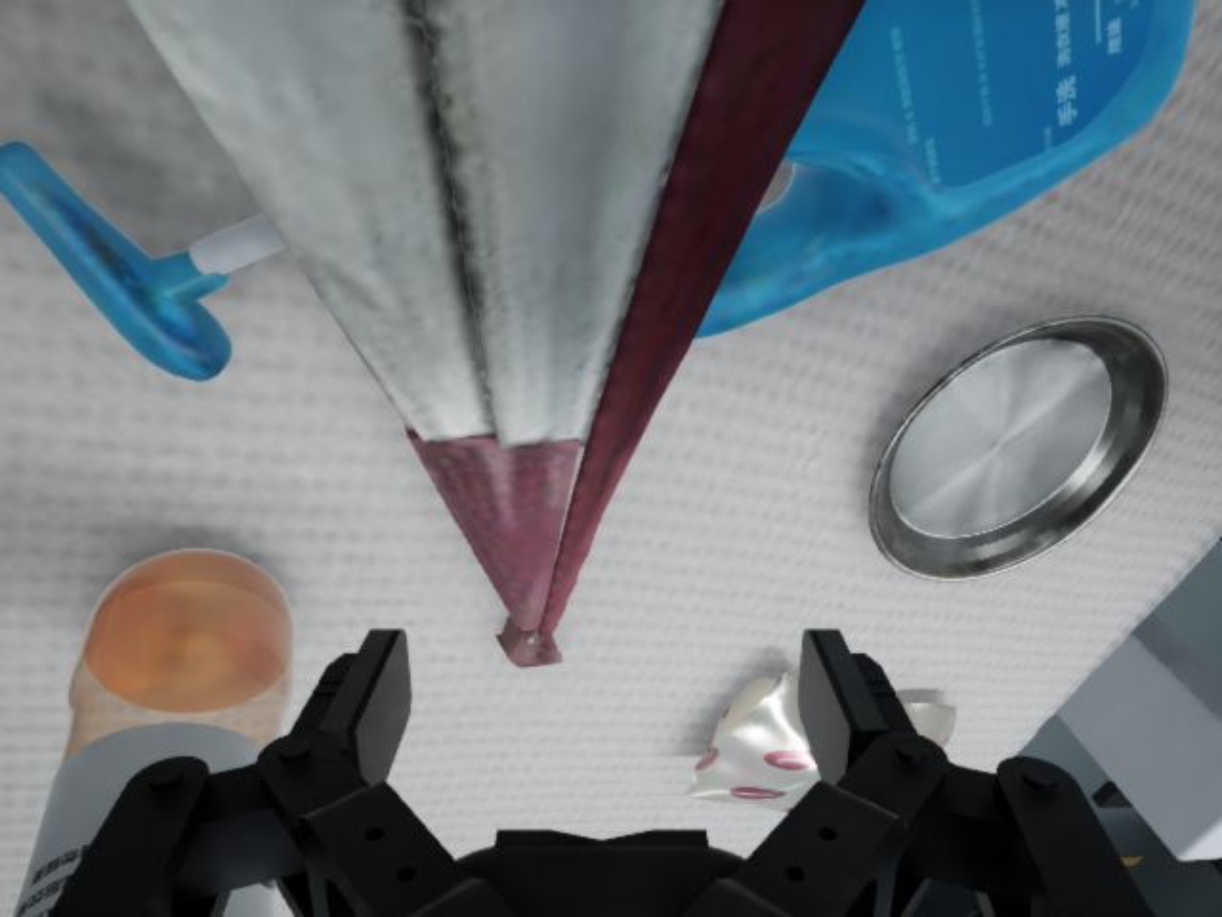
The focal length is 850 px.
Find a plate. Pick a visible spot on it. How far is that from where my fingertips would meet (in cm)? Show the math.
Where the fingertips would meet: pixel (604, 650), depth ≈ 19.0 cm
Plate: pixel (1032, 436), depth ≈ 38.3 cm
Ahead = object depth - fingertip depth = 38.3 - 19.0 = 19.3 cm
Right of the fingertips ≈ 19.1 cm
Down from the fingertips ≈ -5.3 cm
Total distance = sqrt(ahead^2 + right^2 + down^2) = sqrt(19.3^2 + 19.1^2 + (-5.3)^2) = 27.7 cm
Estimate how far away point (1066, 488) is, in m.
0.409
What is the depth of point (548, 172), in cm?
19.6
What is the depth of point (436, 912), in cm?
10.1
